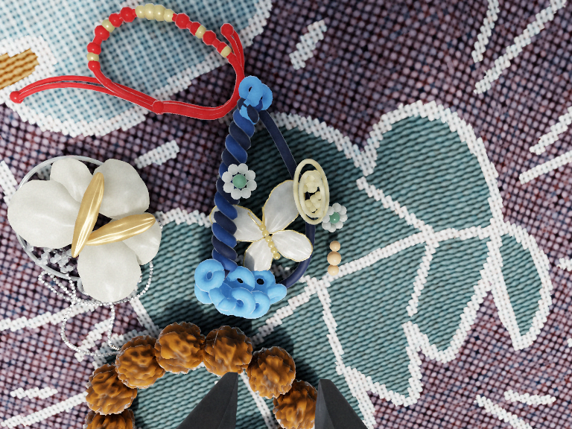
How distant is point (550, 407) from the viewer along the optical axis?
0.201 meters

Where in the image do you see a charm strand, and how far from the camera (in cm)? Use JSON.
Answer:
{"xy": [313, 180], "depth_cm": 15.8}

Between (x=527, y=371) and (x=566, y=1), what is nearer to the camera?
(x=566, y=1)

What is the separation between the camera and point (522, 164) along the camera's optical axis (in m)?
0.175

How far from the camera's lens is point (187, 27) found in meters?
0.157

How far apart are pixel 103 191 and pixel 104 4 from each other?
0.223 feet

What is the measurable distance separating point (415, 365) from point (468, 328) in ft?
0.093

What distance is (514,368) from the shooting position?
0.643 ft

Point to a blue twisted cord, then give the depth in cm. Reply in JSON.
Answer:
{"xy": [234, 301], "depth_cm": 16.1}

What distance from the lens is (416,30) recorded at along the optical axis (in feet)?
0.514

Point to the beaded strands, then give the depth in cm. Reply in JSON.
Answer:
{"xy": [56, 258], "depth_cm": 17.1}

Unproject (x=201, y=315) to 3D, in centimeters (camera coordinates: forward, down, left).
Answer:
(18.6, 4.4, 3.7)

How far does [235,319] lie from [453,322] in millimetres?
96

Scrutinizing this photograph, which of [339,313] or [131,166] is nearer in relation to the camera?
[131,166]

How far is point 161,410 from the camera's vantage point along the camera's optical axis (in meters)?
0.196

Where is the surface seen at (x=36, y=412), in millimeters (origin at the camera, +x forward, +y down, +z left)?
(193, 90, 112)

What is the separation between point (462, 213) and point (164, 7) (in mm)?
139

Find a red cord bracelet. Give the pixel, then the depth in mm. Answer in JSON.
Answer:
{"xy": [131, 96], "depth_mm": 161}

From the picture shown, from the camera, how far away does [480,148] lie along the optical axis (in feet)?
0.552

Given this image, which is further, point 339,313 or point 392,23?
point 339,313

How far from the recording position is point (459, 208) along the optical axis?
174 mm

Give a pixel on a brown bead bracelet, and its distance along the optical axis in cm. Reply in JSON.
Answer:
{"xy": [106, 384], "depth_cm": 17.2}

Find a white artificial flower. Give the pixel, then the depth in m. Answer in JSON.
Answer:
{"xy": [57, 205], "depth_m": 0.159}
